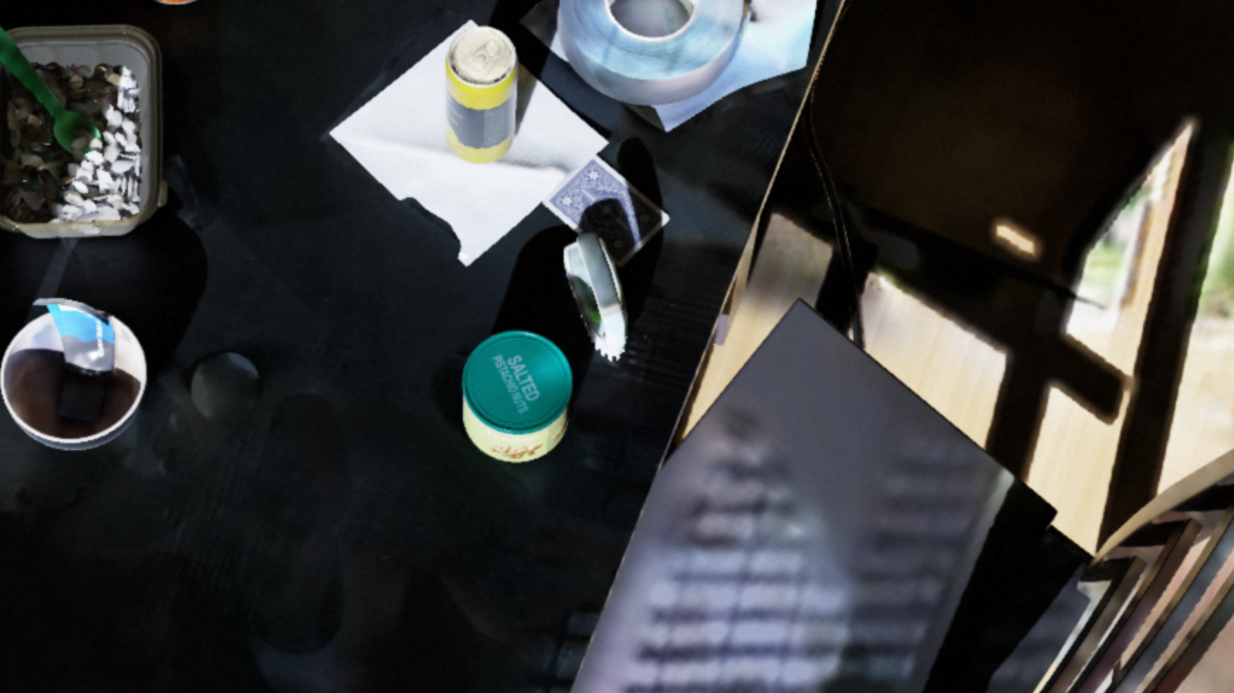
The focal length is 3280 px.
> For a two-finger grasp, how wide is the tall drink can located at column 474, row 61?
A. 3 cm
B. 6 cm
C. 11 cm
B. 6 cm
> Estimate how far the paper napkin located at column 402, row 142 lies from the tall drink can located at column 474, row 61 in the physical scene.
A. 24 cm
B. 15 cm
B. 15 cm
